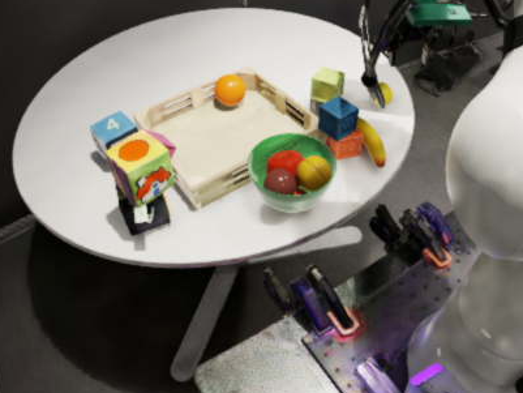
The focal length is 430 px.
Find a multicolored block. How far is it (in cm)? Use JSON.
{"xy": [137, 176], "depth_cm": 62.8}
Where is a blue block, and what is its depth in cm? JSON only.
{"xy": [331, 122], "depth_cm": 77.9}
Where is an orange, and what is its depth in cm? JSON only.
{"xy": [232, 94], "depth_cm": 91.3}
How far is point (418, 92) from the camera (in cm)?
226.0
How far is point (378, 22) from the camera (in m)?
2.048
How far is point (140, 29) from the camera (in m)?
1.280
